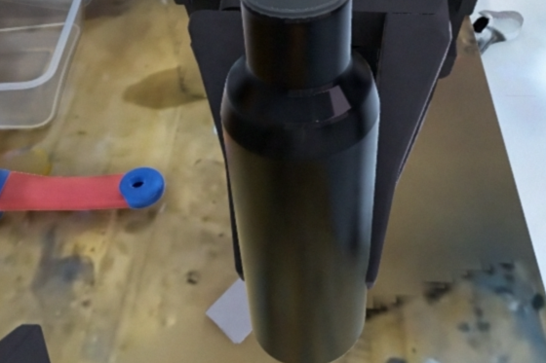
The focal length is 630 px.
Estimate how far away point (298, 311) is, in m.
0.170
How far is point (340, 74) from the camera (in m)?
0.133
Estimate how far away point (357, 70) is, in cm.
13.8
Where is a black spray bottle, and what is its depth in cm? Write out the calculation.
Position in the image: (292, 261)
Opposite edges: (231, 185), (375, 175)
Size in pixels = √((375 − 231)² + (185 − 175)²) = 144 px
Real size ≈ 3.5 cm
Depth = focal length × real size / size in pixels = 630 × 3.5 / 144 = 15.3 cm
